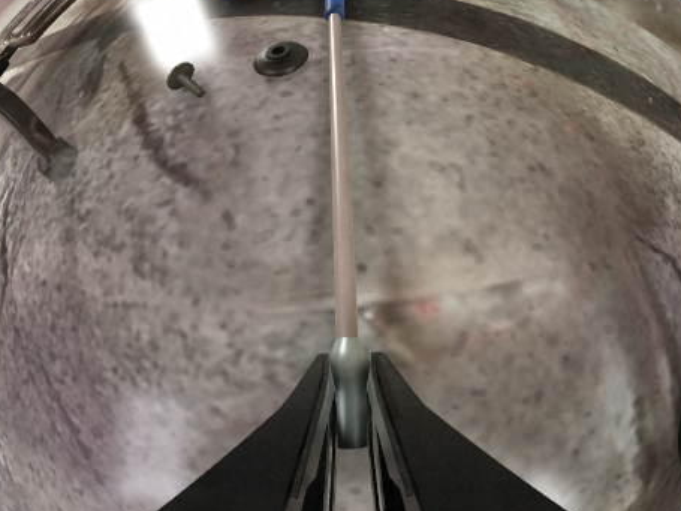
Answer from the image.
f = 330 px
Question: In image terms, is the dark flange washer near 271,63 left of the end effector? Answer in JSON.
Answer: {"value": true}

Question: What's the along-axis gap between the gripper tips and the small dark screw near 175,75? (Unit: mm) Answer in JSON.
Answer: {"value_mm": 108}

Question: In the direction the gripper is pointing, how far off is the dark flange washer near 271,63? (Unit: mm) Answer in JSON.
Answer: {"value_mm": 112}

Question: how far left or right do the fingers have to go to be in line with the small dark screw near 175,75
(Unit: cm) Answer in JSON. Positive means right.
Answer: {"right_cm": -9.6}

